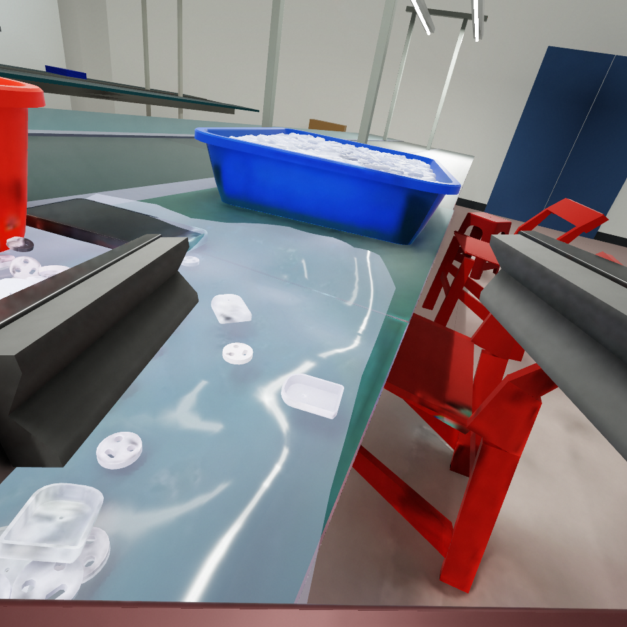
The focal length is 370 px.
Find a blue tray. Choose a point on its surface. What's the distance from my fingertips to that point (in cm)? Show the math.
Where the fingertips would meet: at (336, 252), depth ≈ 11.8 cm
Blue tray: at (310, 186), depth ≈ 50.3 cm
Forward = object depth - fingertip depth = 50.3 - 11.8 = 38.5 cm
Right of the fingertips ≈ -2.1 cm
Down from the fingertips ≈ -15.4 cm
Distance = √(forward² + right² + down²) = √(38.5² + (-2.1)² + (-15.4)²) = 41.5 cm
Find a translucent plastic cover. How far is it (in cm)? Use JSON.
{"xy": [71, 522], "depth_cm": 12.9}
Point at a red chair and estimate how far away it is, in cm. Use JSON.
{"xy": [494, 423], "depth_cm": 70.2}
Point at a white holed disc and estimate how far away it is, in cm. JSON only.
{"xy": [128, 456], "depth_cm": 15.8}
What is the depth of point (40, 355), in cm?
5.0
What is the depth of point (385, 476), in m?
0.851
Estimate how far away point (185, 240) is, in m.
0.099
